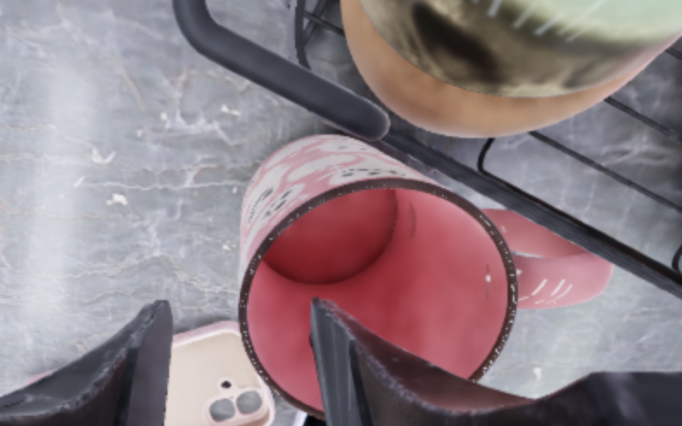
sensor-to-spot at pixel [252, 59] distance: 6.4 cm
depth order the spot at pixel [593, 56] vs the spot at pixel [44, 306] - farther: the spot at pixel [44, 306]
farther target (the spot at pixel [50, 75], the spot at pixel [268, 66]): the spot at pixel [50, 75]
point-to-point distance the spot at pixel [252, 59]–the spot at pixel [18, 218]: 24.4 cm
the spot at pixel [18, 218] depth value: 24.0 cm
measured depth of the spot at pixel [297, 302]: 25.1 cm
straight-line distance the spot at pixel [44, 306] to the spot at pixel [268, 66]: 26.4 cm
